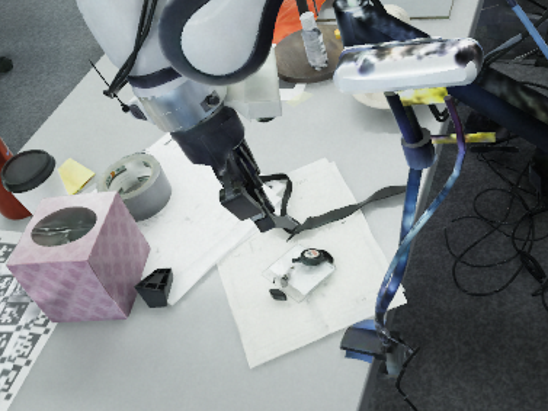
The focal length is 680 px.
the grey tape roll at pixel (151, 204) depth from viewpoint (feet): 3
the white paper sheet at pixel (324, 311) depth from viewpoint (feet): 3
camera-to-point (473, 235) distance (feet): 6
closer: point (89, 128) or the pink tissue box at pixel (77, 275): pink tissue box at pixel (77, 275)
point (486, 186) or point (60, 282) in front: point (60, 282)
